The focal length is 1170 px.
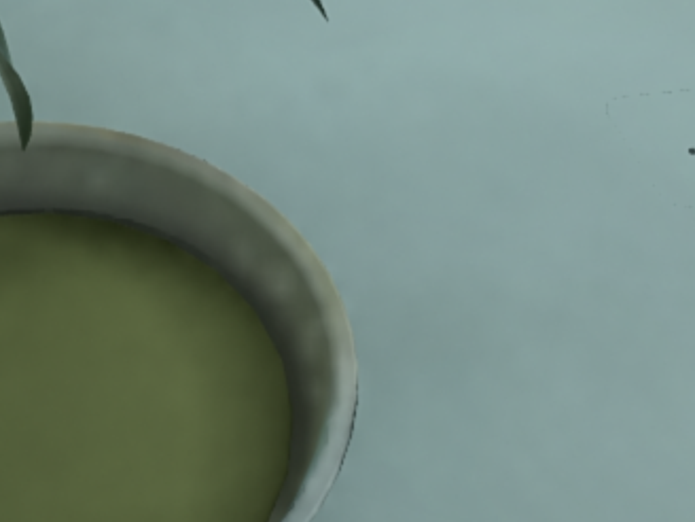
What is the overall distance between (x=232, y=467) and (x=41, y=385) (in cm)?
5.4

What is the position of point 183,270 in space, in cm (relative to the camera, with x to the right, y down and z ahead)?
(-4.8, 0.3, 34.1)

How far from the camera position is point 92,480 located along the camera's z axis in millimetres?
292

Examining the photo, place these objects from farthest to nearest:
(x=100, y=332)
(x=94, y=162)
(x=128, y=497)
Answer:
(x=94, y=162)
(x=100, y=332)
(x=128, y=497)

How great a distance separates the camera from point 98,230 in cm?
34.6

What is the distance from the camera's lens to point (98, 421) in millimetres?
302

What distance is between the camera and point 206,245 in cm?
34.9

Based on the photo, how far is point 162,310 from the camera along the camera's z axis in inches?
12.97

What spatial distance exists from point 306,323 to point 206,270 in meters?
0.039

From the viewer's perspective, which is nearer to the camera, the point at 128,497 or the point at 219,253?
the point at 128,497

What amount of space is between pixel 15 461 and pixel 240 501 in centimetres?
5.6

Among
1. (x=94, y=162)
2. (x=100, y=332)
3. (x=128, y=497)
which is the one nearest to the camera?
(x=128, y=497)

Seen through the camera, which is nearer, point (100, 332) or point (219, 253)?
point (100, 332)

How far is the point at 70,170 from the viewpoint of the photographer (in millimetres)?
346

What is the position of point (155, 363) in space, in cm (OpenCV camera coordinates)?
(-5.2, 2.8, 31.7)

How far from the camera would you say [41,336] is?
0.316 m

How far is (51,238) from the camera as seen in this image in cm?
34.1

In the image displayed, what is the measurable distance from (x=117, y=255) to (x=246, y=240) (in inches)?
1.48

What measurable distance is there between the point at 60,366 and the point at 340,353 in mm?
74

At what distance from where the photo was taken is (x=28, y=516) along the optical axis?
28.4cm

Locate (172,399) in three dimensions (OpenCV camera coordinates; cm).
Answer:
(-4.6, 3.7, 31.1)

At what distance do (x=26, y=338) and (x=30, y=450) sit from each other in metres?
0.035
